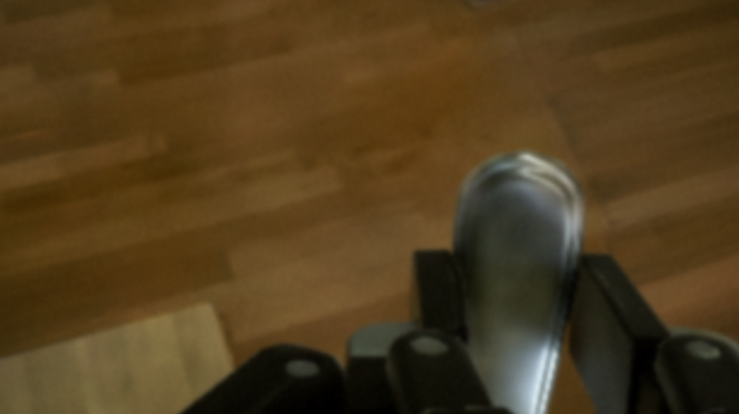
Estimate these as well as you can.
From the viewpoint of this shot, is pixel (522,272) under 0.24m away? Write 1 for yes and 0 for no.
1
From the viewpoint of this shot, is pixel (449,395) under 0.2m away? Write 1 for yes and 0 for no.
1
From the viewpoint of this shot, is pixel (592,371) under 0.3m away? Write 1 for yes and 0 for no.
1
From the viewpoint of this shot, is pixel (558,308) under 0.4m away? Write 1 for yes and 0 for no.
1
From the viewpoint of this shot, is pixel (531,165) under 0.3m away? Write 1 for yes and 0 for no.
1
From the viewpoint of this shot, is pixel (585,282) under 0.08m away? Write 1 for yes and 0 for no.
0
